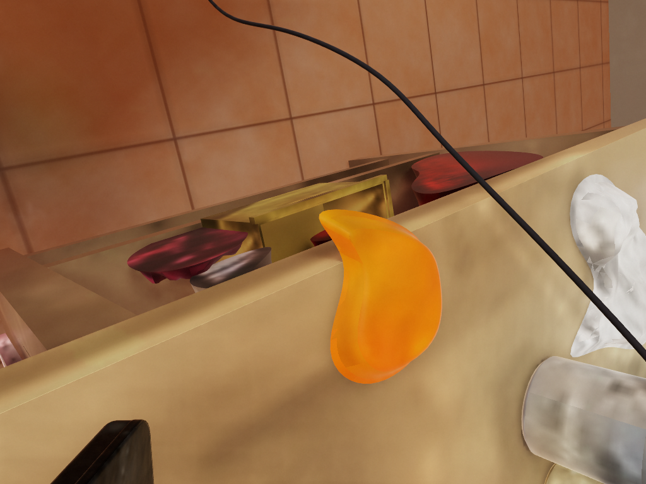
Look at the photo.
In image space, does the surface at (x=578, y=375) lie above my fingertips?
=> Yes.
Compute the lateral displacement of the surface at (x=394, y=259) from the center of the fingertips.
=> It comes to 2.1 cm to the right.
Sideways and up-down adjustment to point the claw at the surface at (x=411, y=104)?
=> Move 3.7 cm to the right and 9.7 cm up to align with the surface at (x=411, y=104).
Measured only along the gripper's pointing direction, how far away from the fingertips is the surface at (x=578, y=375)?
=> That'd be 23.5 cm.
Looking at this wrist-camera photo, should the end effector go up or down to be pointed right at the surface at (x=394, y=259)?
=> Direction: up.
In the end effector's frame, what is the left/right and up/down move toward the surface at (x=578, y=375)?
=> To line the gripper up with the surface at (x=578, y=375) in its own frame, it should move 17.6 cm to the right and 8.7 cm down.
